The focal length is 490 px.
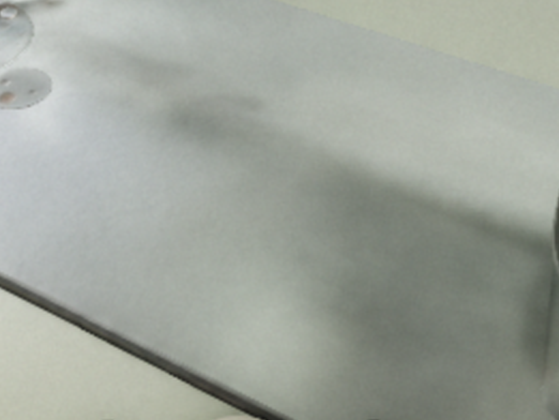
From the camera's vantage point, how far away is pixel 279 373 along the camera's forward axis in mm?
131

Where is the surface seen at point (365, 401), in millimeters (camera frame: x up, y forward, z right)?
(-54, 128, 23)

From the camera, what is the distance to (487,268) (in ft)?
0.53

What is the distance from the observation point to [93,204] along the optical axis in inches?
6.47

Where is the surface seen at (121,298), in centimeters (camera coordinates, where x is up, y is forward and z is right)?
(-2.8, 14.2, -4.9)

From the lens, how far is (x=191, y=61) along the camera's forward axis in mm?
218

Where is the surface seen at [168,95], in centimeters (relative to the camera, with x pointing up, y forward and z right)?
(4.3, 20.3, -4.6)

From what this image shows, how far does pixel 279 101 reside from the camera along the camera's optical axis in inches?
8.07

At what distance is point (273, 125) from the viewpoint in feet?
0.64

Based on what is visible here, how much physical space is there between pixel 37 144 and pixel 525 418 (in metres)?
0.18

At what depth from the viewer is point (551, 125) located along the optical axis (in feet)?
0.68

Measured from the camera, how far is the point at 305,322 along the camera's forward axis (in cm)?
14.2

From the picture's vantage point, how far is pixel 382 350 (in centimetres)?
13.8
